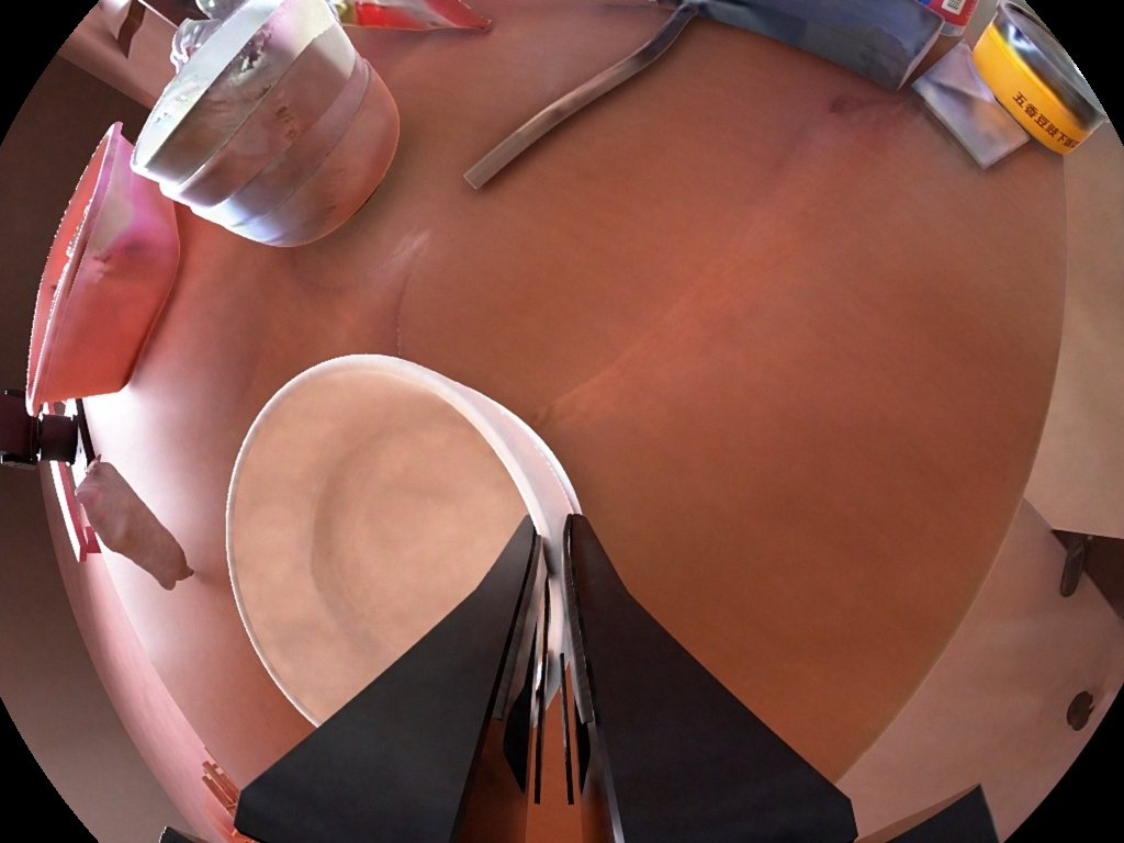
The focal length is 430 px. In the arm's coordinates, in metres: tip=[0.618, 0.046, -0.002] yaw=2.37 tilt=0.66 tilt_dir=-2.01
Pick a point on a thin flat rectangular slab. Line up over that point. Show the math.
Thin flat rectangular slab: at (925, 94)
Going straight down, the gripper lands at: (559, 532)
Offset right in the image ≈ 0.195 m
Offset up in the image ≈ 0.207 m
Image right, in the arm's axes = (cos(yaw), sin(yaw)) = (cos(2.37), sin(2.37)) = (-0.717, 0.697)
Image up, in the arm's axes = (-sin(yaw), cos(yaw)) = (-0.697, -0.717)
Move = offset right * image right + offset up * image up = 0.195 * (-0.717, 0.697) + 0.207 * (-0.697, -0.717) = (-0.284, -0.013) m
Goal = tip + move = (0.618, 0.046) + (-0.284, -0.013) = (0.334, 0.033) m
Length of the move = sqrt((-0.284)^2 + (-0.013)^2) = 0.284 m
Lined up to begin with (within 0.02 m)? 0.284 >= 0.02, so no
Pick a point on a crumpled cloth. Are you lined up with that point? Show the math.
Crumpled cloth: at (116, 498)
Going straight down, the gripper lands at: (559, 532)
Offset right in the image ≈ -0.237 m
Offset up in the image ≈ -0.009 m, after correcting for the viewing angle (in raw pixels, the point is above the landing spot)
Image right, in the arm's axes = (cos(yaw), sin(yaw)) = (cos(2.37), sin(2.37)) = (-0.717, 0.697)
Image up, in the arm's axes = (-sin(yaw), cos(yaw)) = (-0.697, -0.717)
Move = offset right * image right + offset up * image up = -0.237 * (-0.717, 0.697) + (-0.009) * (-0.697, -0.717) = (0.176, -0.159) m
Goal = tip + move = (0.618, 0.046) + (0.176, -0.159) = (0.794, -0.113) m
Length of the move = sqrt(0.176^2 + (-0.159)^2) = 0.237 m
Lined up (within 0.02 m)? 0.237 >= 0.02, so no
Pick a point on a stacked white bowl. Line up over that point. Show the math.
Stacked white bowl: at (178, 141)
Going straight down, the gripper lands at: (559, 532)
Offset right in the image ≈ -0.128 m
Offset up in the image ≈ 0.128 m
Image right, in the arm's axes = (cos(yaw), sin(yaw)) = (cos(2.37), sin(2.37)) = (-0.717, 0.697)
Image up, in the arm's axes = (-sin(yaw), cos(yaw)) = (-0.697, -0.717)
Move = offset right * image right + offset up * image up = -0.128 * (-0.717, 0.697) + 0.128 * (-0.697, -0.717) = (0.003, -0.181) m
Goal = tip + move = (0.618, 0.046) + (0.003, -0.181) = (0.621, -0.135) m
Length of the move = sqrt(0.003^2 + (-0.181)^2) = 0.181 m
Lined up to begin with (within 0.02 m)? 0.181 >= 0.02, so no
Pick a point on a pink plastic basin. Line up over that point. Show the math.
Pink plastic basin: at (100, 278)
Going straight down, the gripper lands at: (559, 532)
Offset right in the image ≈ -0.350 m
Offset up in the image ≈ 0.143 m
Image right, in the arm's axes = (cos(yaw), sin(yaw)) = (cos(2.37), sin(2.37)) = (-0.717, 0.697)
Image up, in the arm's axes = (-sin(yaw), cos(yaw)) = (-0.697, -0.717)
Move = offset right * image right + offset up * image up = -0.350 * (-0.717, 0.697) + 0.143 * (-0.697, -0.717) = (0.151, -0.346) m
Goal = tip + move = (0.618, 0.046) + (0.151, -0.346) = (0.769, -0.300) m
Length of the move = sqrt(0.151^2 + (-0.346)^2) = 0.378 m
Lined up to begin with (within 0.02 m)? 0.378 >= 0.02, so no
